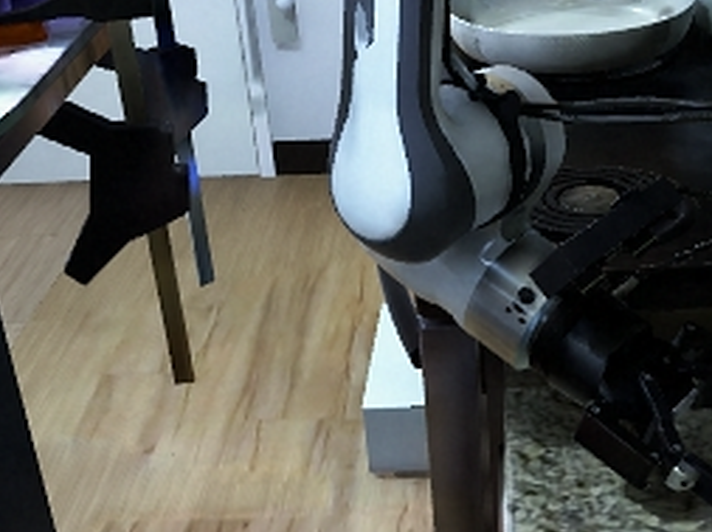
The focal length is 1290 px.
How much extra depth does the spot at pixel (313, 429) have over the spot at pixel (637, 142)?
Answer:
4.0ft.
Is the spot at pixel (229, 516) further away from the camera than the pan at (659, 15)?
Answer:
Yes.
Identify the one closer to the camera: the spot at pixel (634, 330) or the spot at pixel (161, 491).
Answer:
The spot at pixel (634, 330).
